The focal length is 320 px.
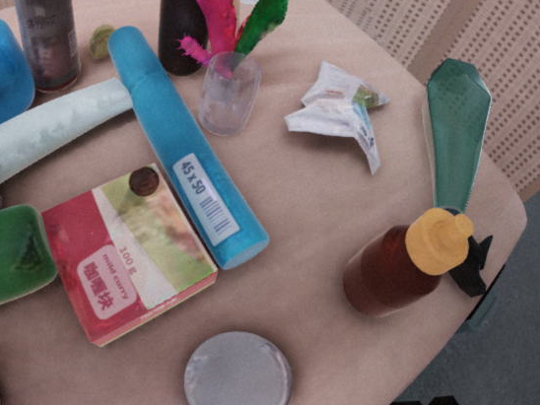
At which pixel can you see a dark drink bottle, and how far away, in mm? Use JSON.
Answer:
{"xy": [41, 33], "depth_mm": 220}

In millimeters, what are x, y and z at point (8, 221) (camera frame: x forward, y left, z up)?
(157, 165, -16)

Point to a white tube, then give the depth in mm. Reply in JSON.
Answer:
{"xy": [4, 157], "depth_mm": 199}

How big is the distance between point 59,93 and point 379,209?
0.368 m

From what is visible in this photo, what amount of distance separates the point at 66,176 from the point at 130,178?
0.247ft

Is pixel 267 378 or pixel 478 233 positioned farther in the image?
pixel 478 233

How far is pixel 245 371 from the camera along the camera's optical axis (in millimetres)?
192

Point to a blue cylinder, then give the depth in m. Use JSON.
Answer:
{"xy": [185, 157], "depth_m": 0.238}

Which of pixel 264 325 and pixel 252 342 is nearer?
pixel 252 342

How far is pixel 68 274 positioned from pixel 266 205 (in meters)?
0.174

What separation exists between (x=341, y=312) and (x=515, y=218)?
340 mm

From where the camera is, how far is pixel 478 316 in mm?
804

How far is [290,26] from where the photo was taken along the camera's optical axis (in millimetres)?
481

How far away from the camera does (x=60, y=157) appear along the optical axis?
0.831 ft

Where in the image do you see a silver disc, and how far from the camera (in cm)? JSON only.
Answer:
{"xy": [242, 392], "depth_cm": 18.5}

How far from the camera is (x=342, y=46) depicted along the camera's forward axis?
19.24 inches

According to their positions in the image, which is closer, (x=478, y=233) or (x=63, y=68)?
(x=63, y=68)

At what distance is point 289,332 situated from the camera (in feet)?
0.766

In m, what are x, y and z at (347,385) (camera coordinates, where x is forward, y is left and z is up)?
(0.220, -0.058, -0.144)

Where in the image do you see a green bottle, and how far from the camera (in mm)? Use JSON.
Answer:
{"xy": [15, 234], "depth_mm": 156}

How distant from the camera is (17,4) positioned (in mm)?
188

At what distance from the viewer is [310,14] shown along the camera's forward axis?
531 mm
